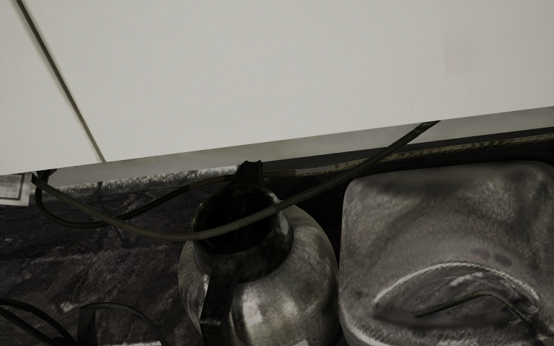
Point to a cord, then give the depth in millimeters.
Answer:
(36, 182), 894 millimeters

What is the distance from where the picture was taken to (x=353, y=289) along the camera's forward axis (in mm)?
880

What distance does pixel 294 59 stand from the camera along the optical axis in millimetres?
463

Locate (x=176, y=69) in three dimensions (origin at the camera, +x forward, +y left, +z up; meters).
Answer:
(0.471, 0.053, 0.054)

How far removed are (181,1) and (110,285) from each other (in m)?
0.680

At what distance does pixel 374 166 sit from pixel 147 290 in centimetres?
30.2

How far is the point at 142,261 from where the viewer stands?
107.9cm

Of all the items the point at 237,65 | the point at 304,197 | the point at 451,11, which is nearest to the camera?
the point at 451,11

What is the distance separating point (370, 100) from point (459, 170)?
477mm

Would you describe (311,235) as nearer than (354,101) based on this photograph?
No

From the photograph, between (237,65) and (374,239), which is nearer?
(237,65)

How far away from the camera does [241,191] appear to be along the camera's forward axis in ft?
2.944

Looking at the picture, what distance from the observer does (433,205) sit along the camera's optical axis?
899mm

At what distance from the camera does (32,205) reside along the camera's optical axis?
1.048 m

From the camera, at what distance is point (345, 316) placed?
873 mm

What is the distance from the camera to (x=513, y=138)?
37.12 inches

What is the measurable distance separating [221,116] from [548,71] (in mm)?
174

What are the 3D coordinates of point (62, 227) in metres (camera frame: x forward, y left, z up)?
(1.076, 0.256, -0.065)
